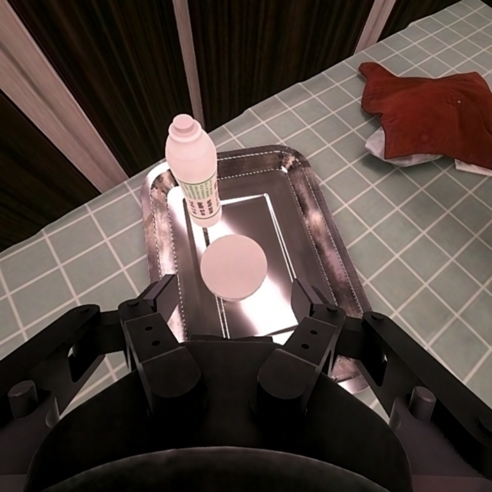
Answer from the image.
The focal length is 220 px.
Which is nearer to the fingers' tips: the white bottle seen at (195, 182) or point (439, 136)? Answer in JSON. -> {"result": "white bottle seen at (195, 182)"}
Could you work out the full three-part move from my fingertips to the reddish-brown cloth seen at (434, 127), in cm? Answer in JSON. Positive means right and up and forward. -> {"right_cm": 22.6, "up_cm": 13.5, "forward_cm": 13.4}
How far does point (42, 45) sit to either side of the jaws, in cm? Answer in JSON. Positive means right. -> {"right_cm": -22.8}
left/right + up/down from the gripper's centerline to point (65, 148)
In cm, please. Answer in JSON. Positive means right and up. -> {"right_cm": -26.9, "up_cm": 12.8}
